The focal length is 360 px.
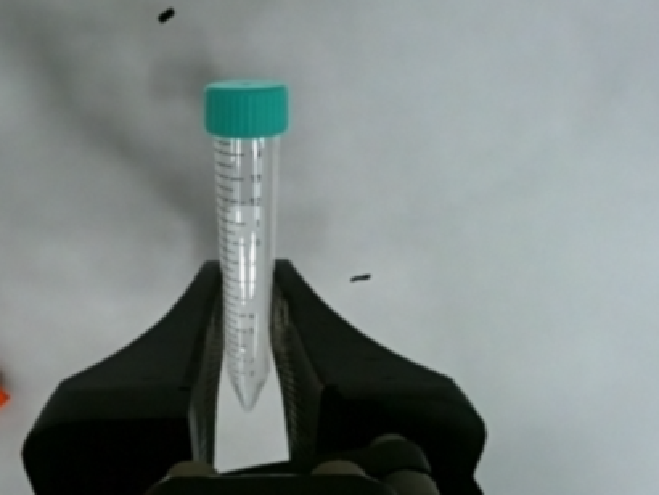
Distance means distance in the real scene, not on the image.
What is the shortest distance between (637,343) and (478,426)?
0.639 ft

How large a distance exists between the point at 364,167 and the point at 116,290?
11.6cm

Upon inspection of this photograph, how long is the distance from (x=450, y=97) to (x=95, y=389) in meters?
0.14

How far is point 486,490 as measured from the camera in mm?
263

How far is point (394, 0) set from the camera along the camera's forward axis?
117mm

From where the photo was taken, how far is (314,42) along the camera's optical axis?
11.5cm

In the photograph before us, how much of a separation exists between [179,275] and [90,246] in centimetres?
3.9

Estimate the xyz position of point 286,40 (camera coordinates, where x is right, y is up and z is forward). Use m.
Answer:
(-0.017, 0.070, 0.113)

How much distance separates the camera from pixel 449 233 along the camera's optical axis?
0.544 ft

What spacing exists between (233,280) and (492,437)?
0.20 meters

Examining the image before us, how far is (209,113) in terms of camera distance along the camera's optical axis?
0.250ft

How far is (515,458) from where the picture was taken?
0.25 metres

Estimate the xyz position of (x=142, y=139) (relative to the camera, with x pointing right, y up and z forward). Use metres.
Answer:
(-0.071, 0.041, 0.114)

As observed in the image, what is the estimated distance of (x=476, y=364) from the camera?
0.21 metres

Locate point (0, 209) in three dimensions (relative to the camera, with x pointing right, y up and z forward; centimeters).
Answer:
(-13.2, 1.5, 11.0)

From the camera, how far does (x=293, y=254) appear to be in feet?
0.50

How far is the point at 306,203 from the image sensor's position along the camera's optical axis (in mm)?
143
